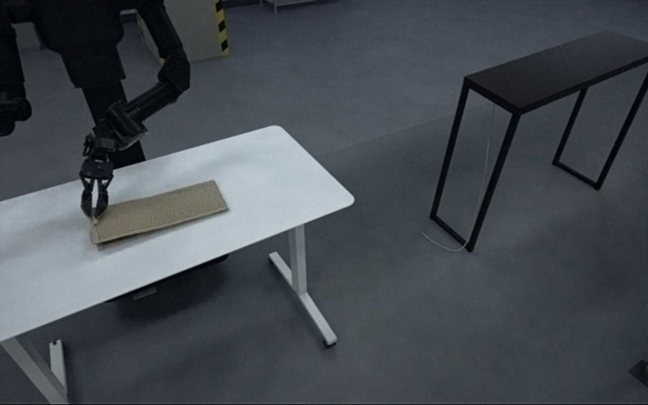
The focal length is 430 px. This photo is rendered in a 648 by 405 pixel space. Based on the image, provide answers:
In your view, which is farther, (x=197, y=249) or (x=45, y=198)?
(x=45, y=198)

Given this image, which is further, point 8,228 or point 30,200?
point 30,200

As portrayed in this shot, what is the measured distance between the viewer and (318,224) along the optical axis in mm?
2508

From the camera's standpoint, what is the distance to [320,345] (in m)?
1.900

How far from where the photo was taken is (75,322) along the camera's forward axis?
77.85 inches

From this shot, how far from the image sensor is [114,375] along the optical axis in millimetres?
1782

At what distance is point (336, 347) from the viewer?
1895mm

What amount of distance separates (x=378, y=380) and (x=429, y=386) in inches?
8.08

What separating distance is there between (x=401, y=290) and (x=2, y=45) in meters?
1.841

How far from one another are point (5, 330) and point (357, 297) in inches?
55.92

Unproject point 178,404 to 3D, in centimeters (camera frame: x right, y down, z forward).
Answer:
(-56.8, 79.1, 169.3)

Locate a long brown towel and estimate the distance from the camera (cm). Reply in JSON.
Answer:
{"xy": [153, 220], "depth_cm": 130.6}

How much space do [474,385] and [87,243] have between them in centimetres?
153.2

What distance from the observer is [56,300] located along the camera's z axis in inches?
43.43

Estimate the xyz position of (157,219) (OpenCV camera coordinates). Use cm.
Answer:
(-50.4, 5.1, 131.2)

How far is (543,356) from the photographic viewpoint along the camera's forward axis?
1.870m

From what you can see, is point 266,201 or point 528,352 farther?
point 528,352

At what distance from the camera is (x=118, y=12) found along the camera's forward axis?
1467 millimetres
